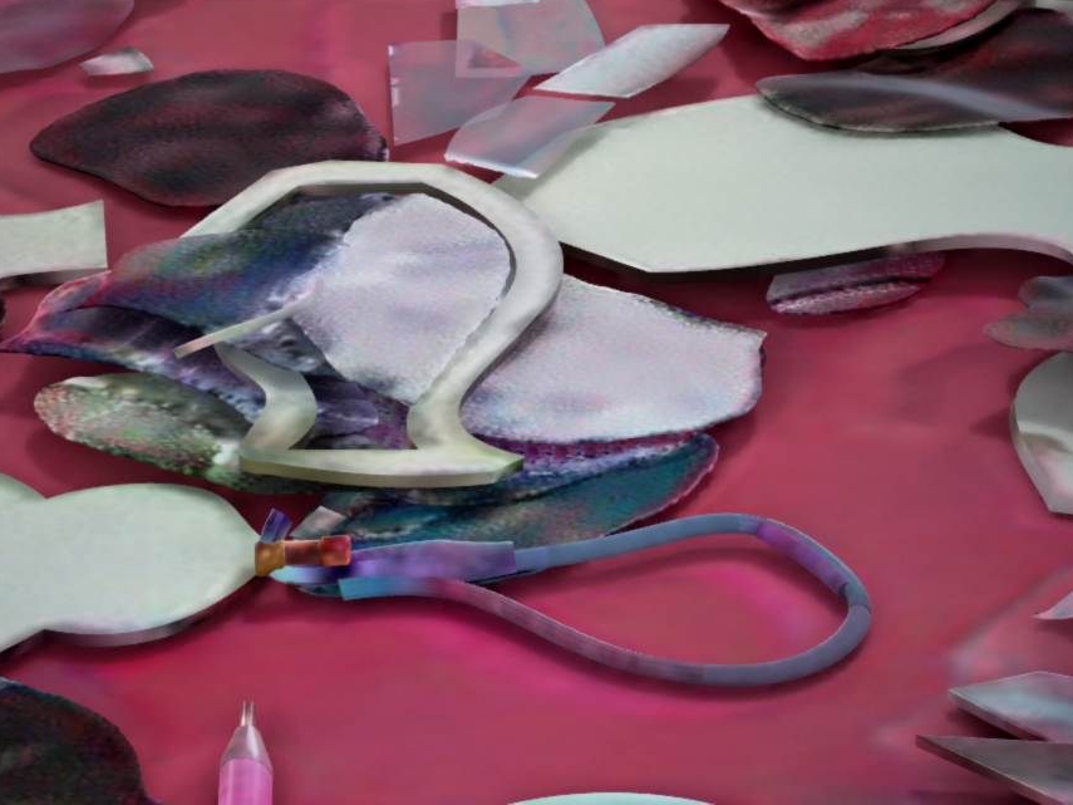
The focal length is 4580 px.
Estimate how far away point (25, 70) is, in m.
0.976
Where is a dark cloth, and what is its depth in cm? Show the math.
Location: (208, 160)
Opposite edges: (76, 170), (356, 104)
Size in pixels = sqrt((356 - 76)^2 + (170 - 104)^2) = 288 px
Physical size ≈ 6.1 cm
Distance = focal length * physical size / size in pixels = 4580 * 6.1 / 288 = 97.0 cm
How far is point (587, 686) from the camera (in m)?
0.761
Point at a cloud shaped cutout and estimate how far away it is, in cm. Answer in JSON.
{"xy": [34, 578], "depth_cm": 79.0}
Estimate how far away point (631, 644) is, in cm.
77.2
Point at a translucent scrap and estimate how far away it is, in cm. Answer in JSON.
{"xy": [68, 10], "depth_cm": 99.9}
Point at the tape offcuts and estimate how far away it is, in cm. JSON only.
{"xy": [497, 18], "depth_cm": 98.4}
